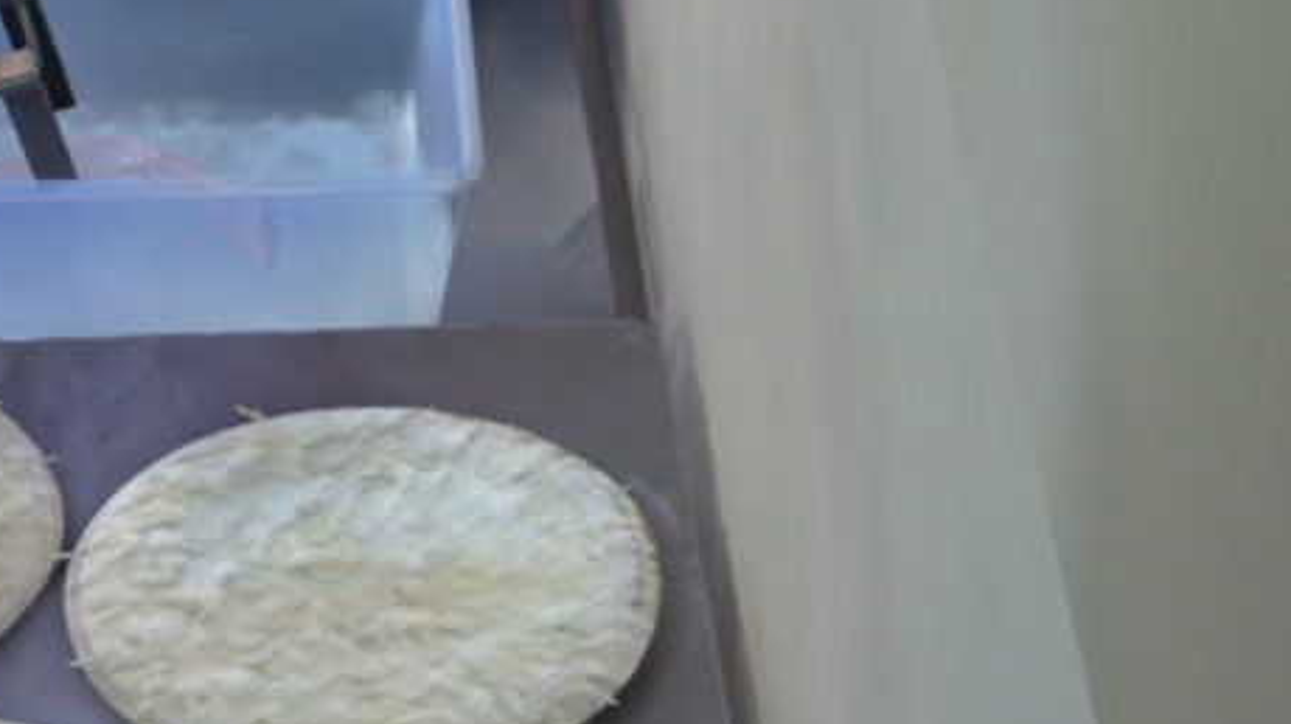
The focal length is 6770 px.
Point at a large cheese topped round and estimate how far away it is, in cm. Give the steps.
Position in the image: (239, 660)
Endpoints: (64, 599), (662, 599)
Apparent size = 662 - 64 = 598 px
Physical size ~ 29.0 cm
Distance = focal length * physical size / apparent size = 6770 * 29.0 / 598 = 328.3 cm
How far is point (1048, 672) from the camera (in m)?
2.353
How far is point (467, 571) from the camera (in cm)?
330.0
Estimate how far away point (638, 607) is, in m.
3.275
